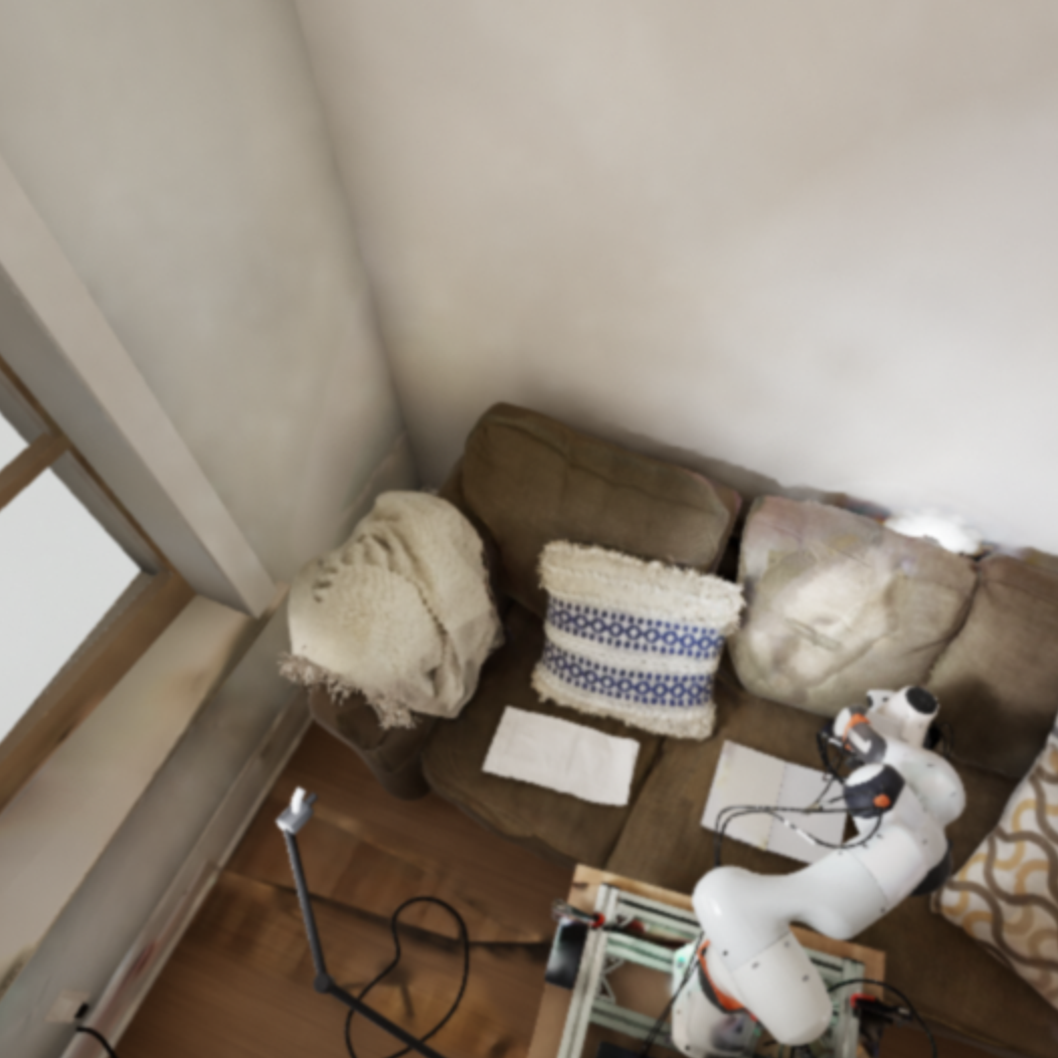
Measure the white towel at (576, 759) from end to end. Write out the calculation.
Actual span: about 34.3 cm
Endpoints: (495, 737), (631, 775)
Span in the image = sqrt((631 - 495)^2 + (775 - 737)^2) = 141 px
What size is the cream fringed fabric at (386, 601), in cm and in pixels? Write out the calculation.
Actual span: about 50.2 cm
Endpoints: (305, 562), (492, 653)
Span in the image = sqrt((492 - 305)^2 + (653 - 562)^2) = 208 px
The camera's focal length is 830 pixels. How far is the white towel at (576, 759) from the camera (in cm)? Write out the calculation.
Depth = focal length * actual span / span in the image = 830 * 34.3 / 141 = 201.9 cm
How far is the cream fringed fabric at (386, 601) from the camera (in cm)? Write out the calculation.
Depth = focal length * actual span / span in the image = 830 * 50.2 / 208 = 200.3 cm
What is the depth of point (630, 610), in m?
1.93
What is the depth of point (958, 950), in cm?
179.0
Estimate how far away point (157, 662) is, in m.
2.04
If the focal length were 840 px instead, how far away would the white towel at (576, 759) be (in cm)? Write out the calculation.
Depth = focal length * actual span / span in the image = 840 * 34.3 / 141 = 204.3 cm
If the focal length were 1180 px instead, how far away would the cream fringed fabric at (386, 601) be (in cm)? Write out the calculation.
Depth = focal length * actual span / span in the image = 1180 * 50.2 / 208 = 284.8 cm
